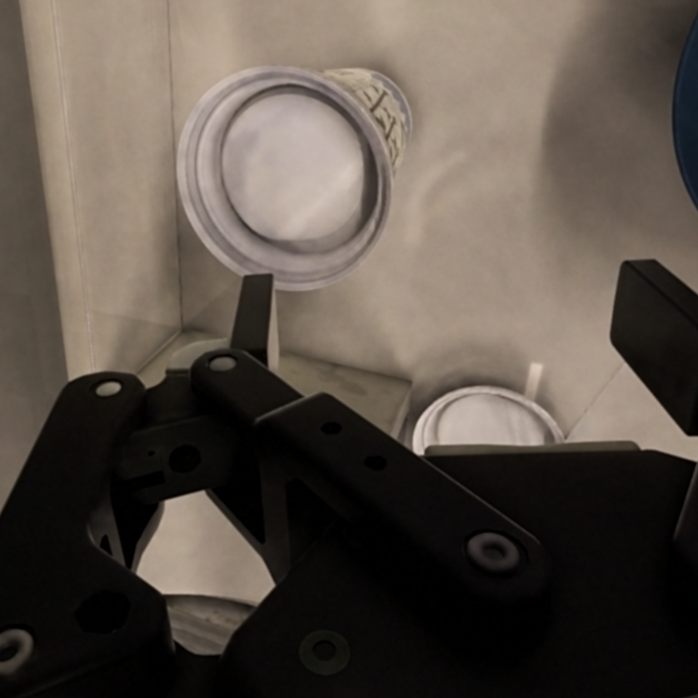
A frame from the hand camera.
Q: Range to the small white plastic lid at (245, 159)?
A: 0.284m.
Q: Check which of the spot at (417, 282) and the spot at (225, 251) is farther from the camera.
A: The spot at (417, 282).
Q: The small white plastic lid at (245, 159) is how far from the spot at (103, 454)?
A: 0.212m.
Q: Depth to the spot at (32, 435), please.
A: 0.372m.
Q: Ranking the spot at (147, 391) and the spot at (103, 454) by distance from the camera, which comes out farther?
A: The spot at (147, 391).
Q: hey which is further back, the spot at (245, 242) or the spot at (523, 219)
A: The spot at (523, 219).
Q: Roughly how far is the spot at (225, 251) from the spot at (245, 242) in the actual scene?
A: 0.010m.
